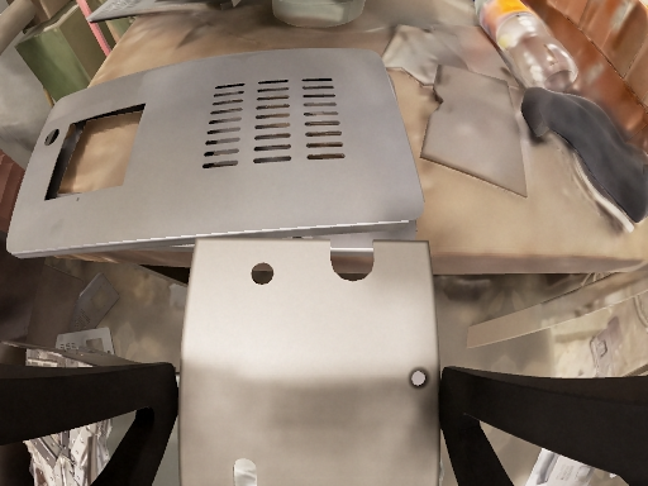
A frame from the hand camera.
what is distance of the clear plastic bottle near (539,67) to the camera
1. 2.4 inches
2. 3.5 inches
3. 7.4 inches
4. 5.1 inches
3. 7.4 inches
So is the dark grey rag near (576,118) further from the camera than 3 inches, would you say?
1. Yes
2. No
1. Yes
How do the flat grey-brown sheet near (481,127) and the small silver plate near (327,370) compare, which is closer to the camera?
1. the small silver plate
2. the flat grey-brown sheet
1. the small silver plate
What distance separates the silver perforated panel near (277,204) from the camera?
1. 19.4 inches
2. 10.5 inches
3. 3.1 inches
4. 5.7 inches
4. 5.7 inches
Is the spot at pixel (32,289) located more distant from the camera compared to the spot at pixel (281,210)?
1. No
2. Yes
2. Yes
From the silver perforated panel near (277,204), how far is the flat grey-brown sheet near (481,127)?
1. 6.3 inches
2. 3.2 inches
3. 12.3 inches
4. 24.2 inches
1. 6.3 inches
